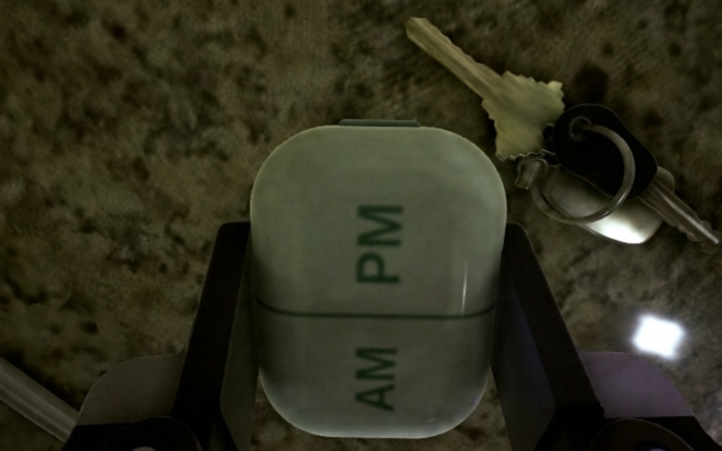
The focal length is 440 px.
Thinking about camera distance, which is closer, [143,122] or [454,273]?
[454,273]

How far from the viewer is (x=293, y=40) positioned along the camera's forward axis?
123 millimetres

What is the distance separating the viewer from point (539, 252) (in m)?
0.139

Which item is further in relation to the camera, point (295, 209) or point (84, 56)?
point (84, 56)

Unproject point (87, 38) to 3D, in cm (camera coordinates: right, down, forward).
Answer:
(-7.7, -5.3, 12.4)

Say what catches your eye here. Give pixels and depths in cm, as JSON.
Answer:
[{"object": "keys", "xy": [594, 181], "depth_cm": 12.2}]

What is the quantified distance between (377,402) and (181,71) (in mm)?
105

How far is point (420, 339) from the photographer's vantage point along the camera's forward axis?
7.4cm

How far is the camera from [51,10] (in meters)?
0.122

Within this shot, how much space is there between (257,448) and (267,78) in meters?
0.130

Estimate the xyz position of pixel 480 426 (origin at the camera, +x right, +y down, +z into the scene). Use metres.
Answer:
(0.043, 0.072, 0.157)

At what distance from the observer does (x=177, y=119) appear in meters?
0.130

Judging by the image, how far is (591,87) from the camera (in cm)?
12.6

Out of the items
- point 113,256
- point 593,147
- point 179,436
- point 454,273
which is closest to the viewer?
point 179,436

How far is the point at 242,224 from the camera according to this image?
8.0 cm

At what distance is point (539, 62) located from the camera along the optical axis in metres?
0.124

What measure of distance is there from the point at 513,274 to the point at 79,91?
0.427 ft
